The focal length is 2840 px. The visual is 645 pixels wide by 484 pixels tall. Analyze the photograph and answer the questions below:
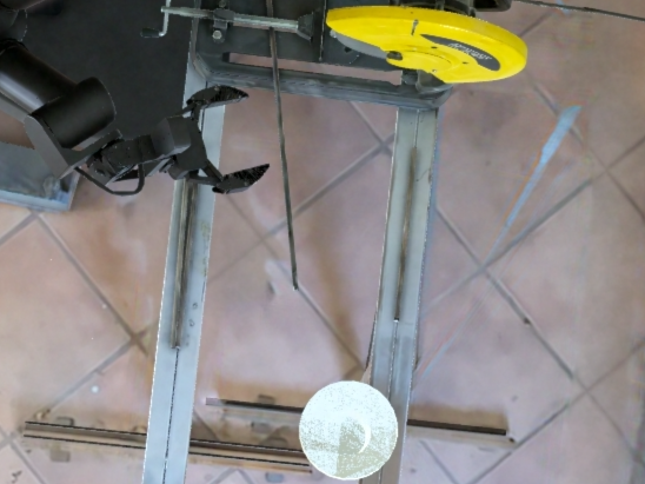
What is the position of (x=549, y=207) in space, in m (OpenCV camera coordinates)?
(0.438, -0.066, 5.499)

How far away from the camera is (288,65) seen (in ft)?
18.108

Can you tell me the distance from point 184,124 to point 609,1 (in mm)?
1692

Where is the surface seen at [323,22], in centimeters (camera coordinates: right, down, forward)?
(0.1, -34.7, 450.9)

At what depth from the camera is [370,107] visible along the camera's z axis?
18.089ft

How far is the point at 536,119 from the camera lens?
5.527 m

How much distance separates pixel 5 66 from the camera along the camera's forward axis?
4.246 meters

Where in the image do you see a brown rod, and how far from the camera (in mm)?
[191, 213], 4502 mm

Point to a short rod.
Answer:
[178,294]

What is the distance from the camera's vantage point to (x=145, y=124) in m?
5.223

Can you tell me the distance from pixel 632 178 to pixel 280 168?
0.684 meters

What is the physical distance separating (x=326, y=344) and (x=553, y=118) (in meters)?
0.629

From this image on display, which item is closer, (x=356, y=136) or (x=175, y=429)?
(x=175, y=429)

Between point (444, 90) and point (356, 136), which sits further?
point (356, 136)

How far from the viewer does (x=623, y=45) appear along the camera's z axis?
18.242 feet

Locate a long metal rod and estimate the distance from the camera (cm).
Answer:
(278, 108), 447.5 cm

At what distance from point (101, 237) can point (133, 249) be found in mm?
65

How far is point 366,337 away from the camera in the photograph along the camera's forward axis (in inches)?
214.13

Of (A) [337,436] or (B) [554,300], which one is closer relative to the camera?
(A) [337,436]

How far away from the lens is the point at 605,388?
17.868 feet
